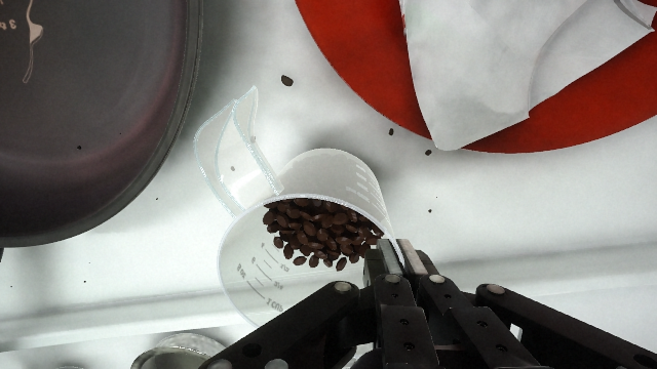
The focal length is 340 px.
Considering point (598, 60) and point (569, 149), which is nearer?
point (598, 60)

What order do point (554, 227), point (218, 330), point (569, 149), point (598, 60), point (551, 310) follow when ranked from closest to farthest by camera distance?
point (551, 310) < point (598, 60) < point (569, 149) < point (554, 227) < point (218, 330)

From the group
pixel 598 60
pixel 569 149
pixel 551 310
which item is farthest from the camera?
pixel 569 149

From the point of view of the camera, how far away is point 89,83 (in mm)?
223

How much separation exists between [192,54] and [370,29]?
3.68 inches

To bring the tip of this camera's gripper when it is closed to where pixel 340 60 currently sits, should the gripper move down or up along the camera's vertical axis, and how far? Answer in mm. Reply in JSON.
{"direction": "up", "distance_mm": 104}

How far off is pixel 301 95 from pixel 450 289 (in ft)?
0.491

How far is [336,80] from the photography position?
0.698 ft

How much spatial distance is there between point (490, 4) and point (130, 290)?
0.331 metres

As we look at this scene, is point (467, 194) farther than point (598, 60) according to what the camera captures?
Yes

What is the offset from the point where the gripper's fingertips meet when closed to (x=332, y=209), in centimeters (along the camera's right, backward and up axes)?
(-2.8, -2.3, 2.2)

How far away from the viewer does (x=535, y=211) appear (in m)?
0.233

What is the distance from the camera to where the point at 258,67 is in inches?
8.43

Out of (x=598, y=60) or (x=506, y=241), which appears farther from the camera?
(x=506, y=241)

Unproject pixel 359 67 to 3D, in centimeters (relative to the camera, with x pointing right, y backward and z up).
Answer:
(1.7, -18.8, 6.5)

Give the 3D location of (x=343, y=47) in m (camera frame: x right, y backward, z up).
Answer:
(0.008, -0.185, 0.074)

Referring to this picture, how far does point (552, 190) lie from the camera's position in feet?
0.743

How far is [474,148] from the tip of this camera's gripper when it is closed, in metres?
0.084

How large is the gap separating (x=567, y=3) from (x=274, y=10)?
14.9cm

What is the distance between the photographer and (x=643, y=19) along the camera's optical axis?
0.165 m

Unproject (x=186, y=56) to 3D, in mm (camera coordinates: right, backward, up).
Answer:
(-66, -158, 59)

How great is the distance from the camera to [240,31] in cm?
20.7

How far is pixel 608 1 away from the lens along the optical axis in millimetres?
164

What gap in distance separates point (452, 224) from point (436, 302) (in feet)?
0.472

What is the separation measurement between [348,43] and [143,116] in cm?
14.5

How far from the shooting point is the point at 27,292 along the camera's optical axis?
0.999ft

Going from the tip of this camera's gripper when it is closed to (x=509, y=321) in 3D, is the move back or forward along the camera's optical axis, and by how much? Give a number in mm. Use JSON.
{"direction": "back", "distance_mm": 60}
